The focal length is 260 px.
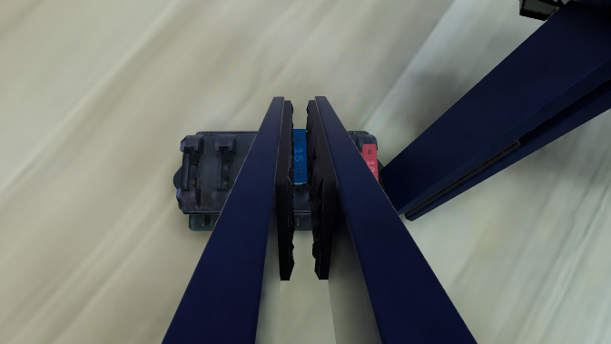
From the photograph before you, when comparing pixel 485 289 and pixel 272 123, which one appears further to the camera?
pixel 485 289

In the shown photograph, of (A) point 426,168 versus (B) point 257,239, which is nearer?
(B) point 257,239

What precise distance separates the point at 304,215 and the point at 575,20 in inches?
4.65

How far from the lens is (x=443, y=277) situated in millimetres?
136

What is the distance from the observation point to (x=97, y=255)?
0.131 m

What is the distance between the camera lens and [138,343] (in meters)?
0.125

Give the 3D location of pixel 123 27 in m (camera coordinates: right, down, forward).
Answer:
(-0.111, -0.088, 0.154)

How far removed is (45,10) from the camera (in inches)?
6.07

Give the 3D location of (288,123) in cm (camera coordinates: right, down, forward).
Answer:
(-0.4, -1.2, 6.5)

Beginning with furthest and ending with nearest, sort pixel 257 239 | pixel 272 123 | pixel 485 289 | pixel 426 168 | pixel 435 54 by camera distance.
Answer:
pixel 435 54, pixel 485 289, pixel 426 168, pixel 272 123, pixel 257 239

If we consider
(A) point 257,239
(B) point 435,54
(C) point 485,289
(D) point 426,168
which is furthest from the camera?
(B) point 435,54

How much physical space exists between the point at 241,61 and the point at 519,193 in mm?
172

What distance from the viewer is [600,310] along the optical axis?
13.6cm

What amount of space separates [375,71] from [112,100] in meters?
0.154

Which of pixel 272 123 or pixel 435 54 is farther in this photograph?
pixel 435 54

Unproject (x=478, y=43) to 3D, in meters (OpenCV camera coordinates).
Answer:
(0.105, -0.078, 0.160)

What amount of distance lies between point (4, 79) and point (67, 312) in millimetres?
138

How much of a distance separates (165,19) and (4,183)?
128 mm

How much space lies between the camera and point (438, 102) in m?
0.153

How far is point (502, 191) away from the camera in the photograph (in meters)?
0.145

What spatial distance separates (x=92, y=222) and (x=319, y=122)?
0.140 meters

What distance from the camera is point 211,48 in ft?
0.504

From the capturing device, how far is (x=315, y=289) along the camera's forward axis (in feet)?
0.434
